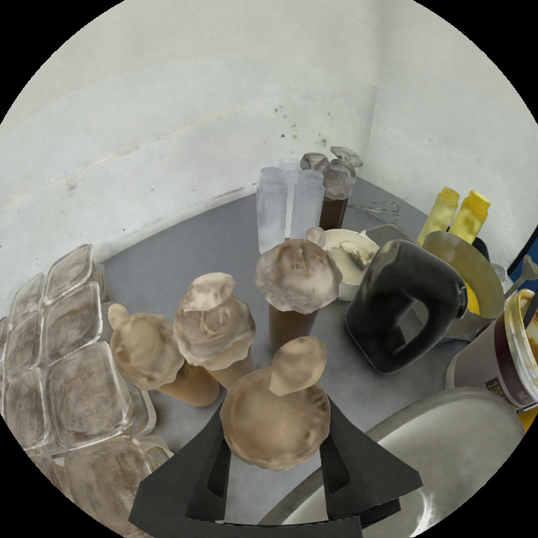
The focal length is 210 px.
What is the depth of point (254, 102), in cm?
44.2
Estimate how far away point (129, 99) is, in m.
0.267
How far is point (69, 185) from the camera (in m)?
0.285
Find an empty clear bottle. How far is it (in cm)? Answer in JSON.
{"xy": [303, 192], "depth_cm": 32.6}
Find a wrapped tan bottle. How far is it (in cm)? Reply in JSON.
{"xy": [268, 427], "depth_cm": 7.1}
